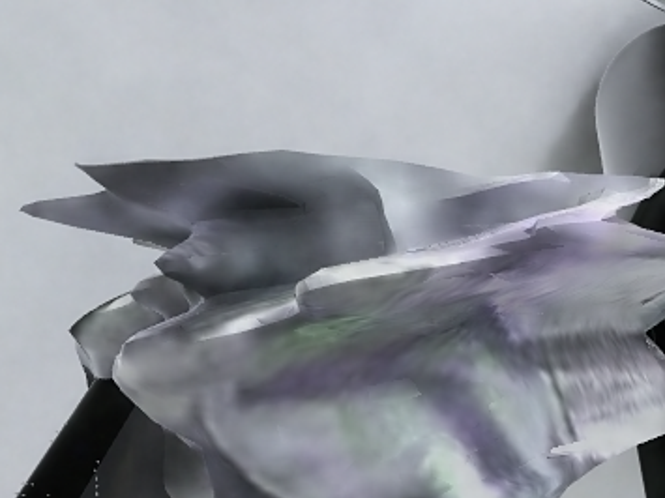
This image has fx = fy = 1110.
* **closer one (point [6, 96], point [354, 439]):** point [354, 439]
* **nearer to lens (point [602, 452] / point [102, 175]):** point [102, 175]
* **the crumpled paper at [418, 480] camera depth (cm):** 9.3
